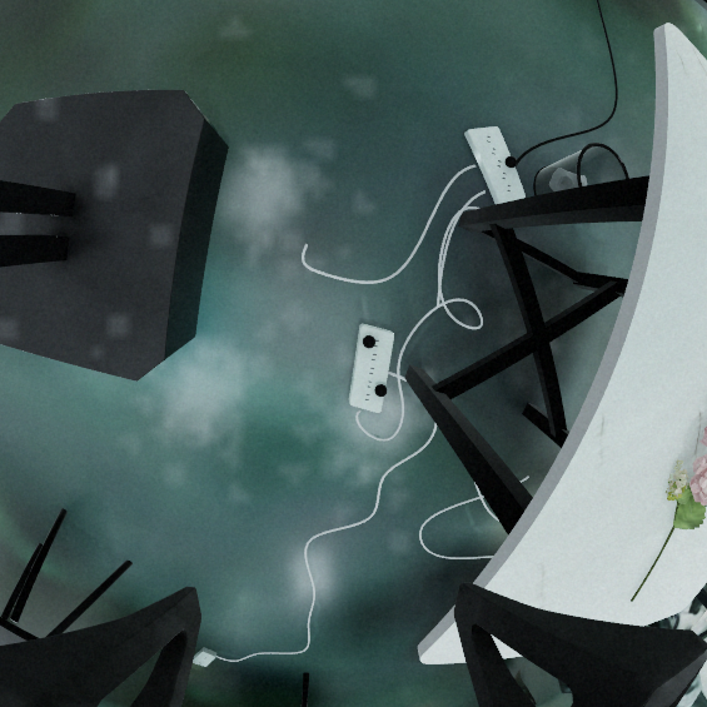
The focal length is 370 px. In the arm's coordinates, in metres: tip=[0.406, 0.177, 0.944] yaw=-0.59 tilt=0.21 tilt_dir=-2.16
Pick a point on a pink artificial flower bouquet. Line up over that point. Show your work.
Pink artificial flower bouquet: pixel (690, 496)
Spot straight below the gripper: (316, 295)
Offset right in the image ≈ 0.387 m
Offset up in the image ≈ -0.100 m
Image right, in the arm's axes = (cos(yaw), sin(yaw)) = (cos(-0.59), sin(-0.59)) = (0.831, -0.556)
Image up, in the arm's axes = (-sin(yaw), cos(yaw)) = (0.556, 0.831)
Move = offset right × image right + offset up × image up = 0.387 × (0.831, -0.556) + (-0.100) × (0.556, 0.831) = (0.266, -0.298) m
New position = tip + move = (0.406, 0.177) + (0.266, -0.298) = (0.672, -0.121) m
Length of the move = √(0.266² + (-0.298)²) = 0.399 m
Lined up to begin with (within 0.02 m)? 0.399 ≥ 0.02, so no
